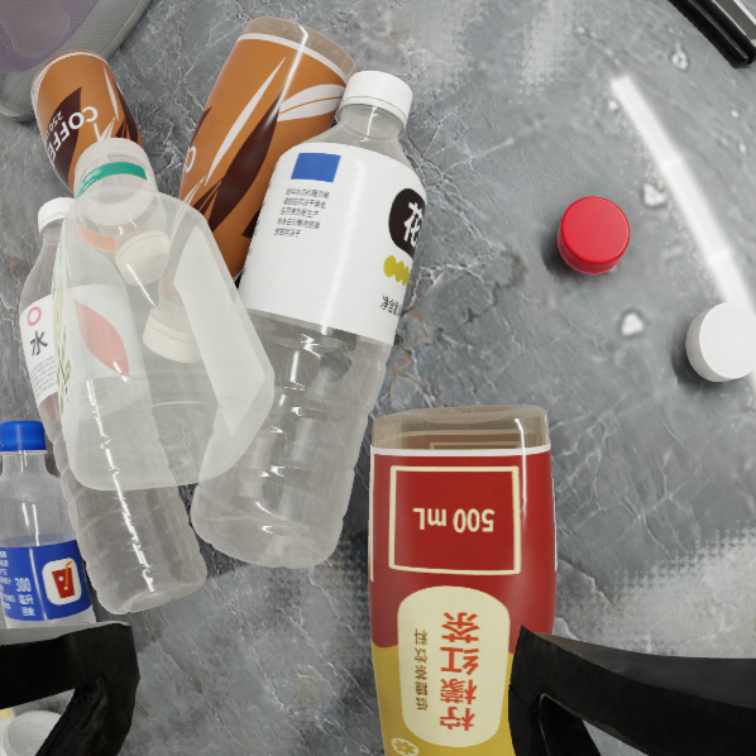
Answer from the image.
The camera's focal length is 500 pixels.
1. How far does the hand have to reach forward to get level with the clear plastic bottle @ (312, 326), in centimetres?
I'd say 9 centimeters.
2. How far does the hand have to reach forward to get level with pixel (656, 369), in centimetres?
I'd say 11 centimeters.
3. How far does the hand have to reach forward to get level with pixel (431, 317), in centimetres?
I'd say 14 centimeters.
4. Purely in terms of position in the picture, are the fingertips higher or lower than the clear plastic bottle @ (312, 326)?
In the picture, the fingertips appear lower than the clear plastic bottle @ (312, 326).
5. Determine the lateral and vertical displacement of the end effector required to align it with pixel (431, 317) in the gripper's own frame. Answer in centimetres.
To line the gripper up with pixel (431, 317) in its own frame, it should move 4 centimeters right and 8 centimeters up.
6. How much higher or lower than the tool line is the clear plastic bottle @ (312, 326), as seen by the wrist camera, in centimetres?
Offset is 7 centimeters up.
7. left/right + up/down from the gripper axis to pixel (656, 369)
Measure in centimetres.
13 centimeters right and 5 centimeters up should do it.
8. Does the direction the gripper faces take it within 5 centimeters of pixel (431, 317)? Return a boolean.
false
